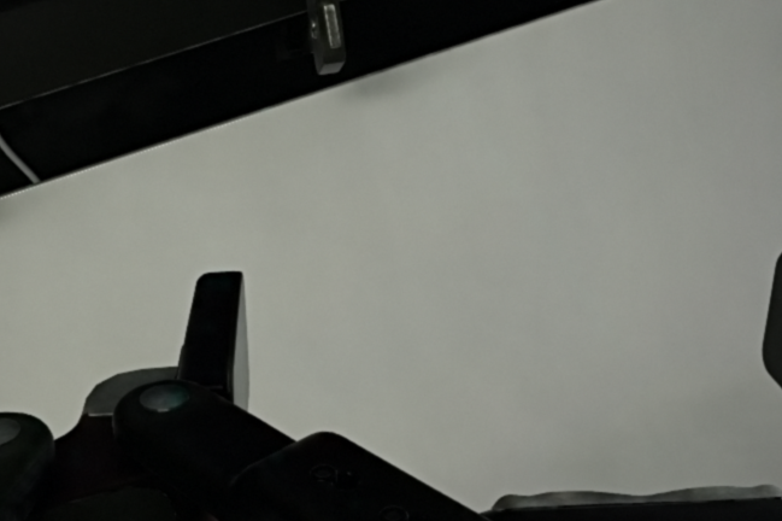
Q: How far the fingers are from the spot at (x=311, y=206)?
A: 314 millimetres.
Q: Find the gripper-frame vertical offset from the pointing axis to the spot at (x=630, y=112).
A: Down by 52 millimetres.
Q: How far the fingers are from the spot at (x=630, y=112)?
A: 355 millimetres.
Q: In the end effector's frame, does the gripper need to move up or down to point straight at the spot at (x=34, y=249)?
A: Down.
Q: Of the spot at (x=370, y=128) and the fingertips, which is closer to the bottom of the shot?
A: The fingertips.
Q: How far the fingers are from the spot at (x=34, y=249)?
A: 341 millimetres.
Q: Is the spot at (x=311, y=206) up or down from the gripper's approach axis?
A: Down.
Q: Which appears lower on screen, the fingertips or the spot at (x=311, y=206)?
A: The fingertips.
